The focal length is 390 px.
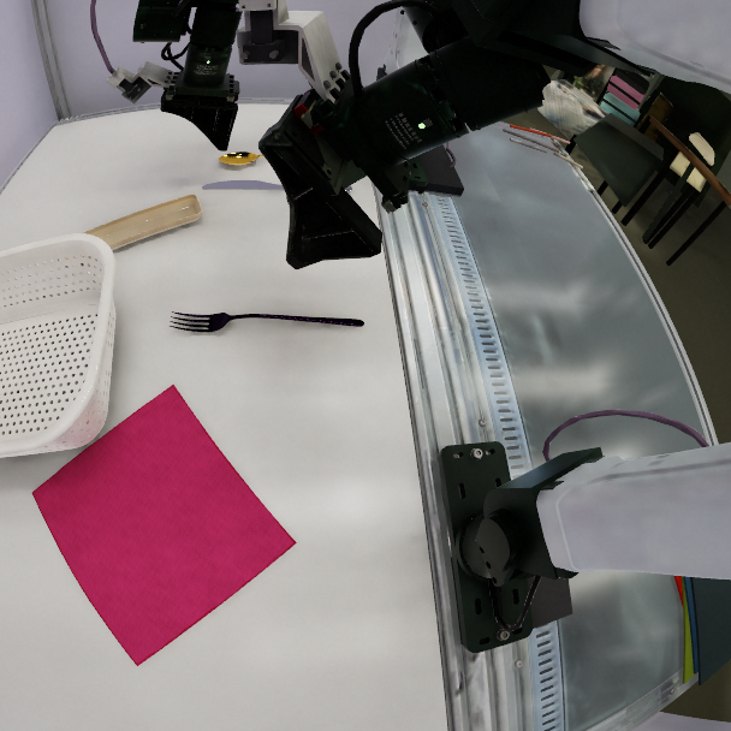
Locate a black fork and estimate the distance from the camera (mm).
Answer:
(219, 318), 400 mm

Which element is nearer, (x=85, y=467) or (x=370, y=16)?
(x=370, y=16)

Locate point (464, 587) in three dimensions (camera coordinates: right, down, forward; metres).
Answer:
(0.087, 0.195, 0.297)

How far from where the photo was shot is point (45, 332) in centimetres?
34.9

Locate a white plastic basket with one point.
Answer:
(93, 416)

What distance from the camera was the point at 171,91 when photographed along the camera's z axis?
13.71 inches

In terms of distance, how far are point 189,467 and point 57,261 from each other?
0.909ft

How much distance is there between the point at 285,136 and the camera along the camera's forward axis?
0.17 metres

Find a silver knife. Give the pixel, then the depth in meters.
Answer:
[256,184], 0.521 meters

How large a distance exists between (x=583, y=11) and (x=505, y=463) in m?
0.36

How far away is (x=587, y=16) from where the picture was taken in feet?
0.28

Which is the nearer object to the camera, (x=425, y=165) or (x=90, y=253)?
(x=90, y=253)

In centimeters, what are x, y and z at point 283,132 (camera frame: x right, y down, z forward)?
(-4.1, -11.7, 16.9)

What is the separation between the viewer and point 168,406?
13.66 inches

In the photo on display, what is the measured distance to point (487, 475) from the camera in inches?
13.77

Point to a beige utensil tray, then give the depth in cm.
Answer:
(161, 223), 45.6 cm

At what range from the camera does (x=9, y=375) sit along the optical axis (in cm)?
31.5

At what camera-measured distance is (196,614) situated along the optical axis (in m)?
0.26

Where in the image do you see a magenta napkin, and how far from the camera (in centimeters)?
(167, 526), 29.5 centimeters

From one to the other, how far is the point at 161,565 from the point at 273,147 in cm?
33.1

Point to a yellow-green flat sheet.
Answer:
(688, 664)

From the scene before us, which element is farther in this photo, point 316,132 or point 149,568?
point 149,568

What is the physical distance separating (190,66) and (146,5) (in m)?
0.10
